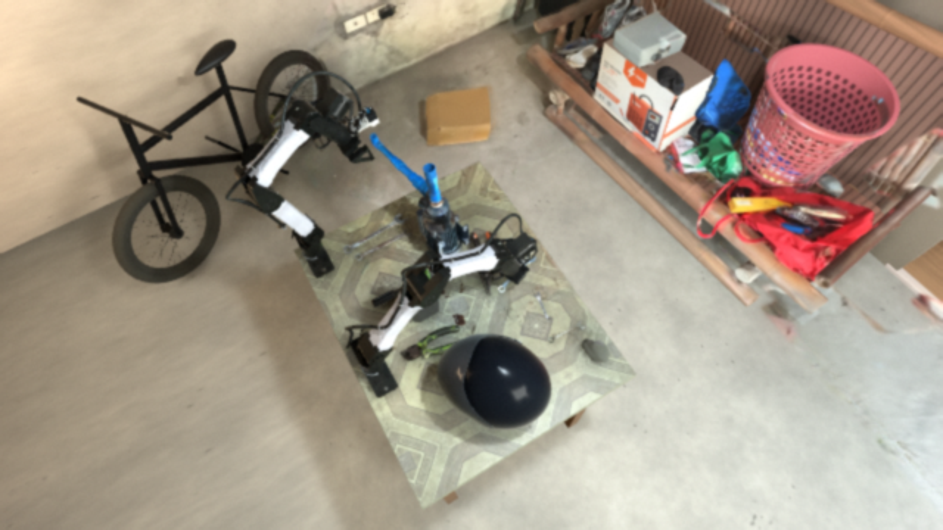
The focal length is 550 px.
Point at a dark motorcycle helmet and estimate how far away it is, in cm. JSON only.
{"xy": [509, 370], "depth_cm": 135.5}
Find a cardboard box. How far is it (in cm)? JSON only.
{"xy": [473, 115], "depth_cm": 310.9}
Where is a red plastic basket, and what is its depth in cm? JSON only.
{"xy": [828, 84], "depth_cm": 219.0}
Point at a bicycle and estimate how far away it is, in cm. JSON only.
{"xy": [127, 256], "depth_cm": 237.9}
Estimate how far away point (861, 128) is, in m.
2.11
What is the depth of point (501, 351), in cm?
138.9
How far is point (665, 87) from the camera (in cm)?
226.2
